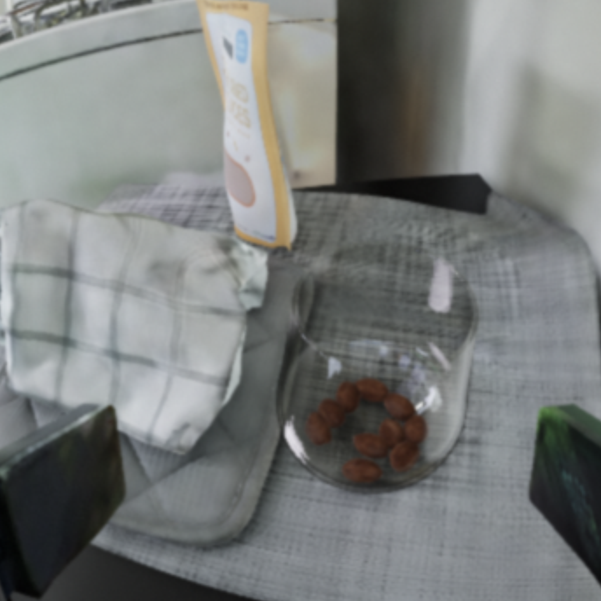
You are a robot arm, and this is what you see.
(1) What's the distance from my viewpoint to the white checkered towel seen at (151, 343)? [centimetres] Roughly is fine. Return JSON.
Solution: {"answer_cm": 23}
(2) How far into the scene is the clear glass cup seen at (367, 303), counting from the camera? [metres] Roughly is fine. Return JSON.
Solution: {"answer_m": 0.23}
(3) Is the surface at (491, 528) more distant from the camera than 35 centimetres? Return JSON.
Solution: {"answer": false}
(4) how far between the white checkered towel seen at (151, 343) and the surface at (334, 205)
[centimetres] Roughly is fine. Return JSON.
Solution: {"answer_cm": 23}
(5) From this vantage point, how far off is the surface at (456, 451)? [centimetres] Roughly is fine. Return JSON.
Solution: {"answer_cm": 23}
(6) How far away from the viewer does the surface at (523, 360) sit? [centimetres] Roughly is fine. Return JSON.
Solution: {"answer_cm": 27}
